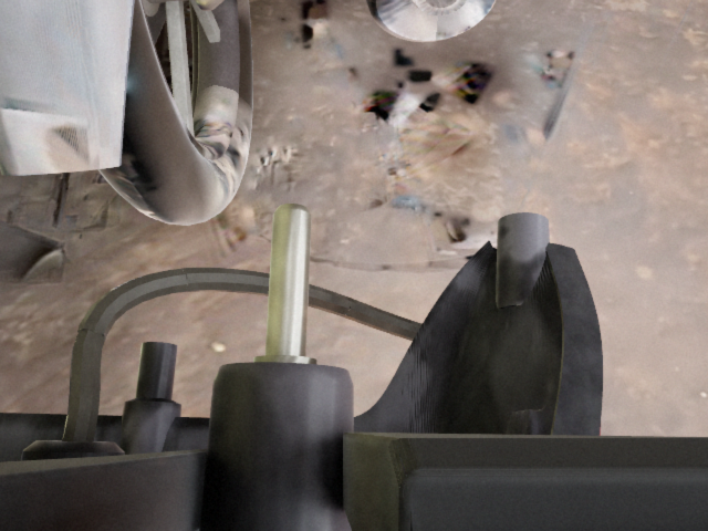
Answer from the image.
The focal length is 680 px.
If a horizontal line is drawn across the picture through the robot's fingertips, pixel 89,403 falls above it.
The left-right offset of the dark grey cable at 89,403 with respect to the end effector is 4.0 cm to the left.
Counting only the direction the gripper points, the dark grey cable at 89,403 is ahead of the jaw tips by 2.4 cm.
